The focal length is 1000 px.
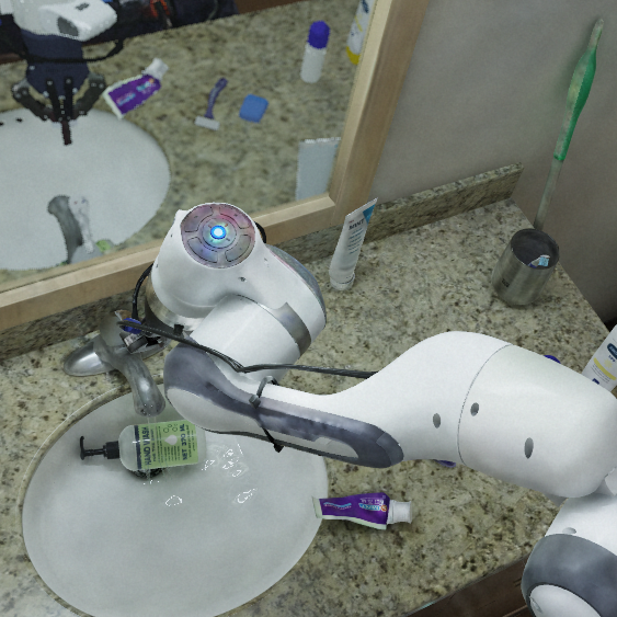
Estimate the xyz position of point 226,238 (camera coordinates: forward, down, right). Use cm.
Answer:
(92.6, -6.5, -7.6)

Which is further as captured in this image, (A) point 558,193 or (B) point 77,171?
(A) point 558,193

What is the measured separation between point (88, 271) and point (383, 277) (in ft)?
1.59

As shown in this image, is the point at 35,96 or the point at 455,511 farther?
the point at 455,511

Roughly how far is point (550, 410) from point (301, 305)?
0.29m

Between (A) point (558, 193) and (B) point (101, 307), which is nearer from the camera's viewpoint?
(B) point (101, 307)

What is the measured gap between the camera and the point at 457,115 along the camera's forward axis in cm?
148.5

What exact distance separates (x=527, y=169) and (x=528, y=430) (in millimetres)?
1027

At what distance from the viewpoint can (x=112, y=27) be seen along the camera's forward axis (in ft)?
3.44

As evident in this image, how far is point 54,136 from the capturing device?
1137 millimetres

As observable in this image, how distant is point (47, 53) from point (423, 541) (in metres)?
0.80

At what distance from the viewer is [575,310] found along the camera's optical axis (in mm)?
1628

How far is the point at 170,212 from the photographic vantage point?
53.20 inches

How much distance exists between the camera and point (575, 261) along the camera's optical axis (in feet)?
7.07

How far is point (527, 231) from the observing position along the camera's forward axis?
157.0 centimetres

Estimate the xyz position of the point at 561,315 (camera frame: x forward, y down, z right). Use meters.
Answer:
(1.619, 0.011, 0.409)

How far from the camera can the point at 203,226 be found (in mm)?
928

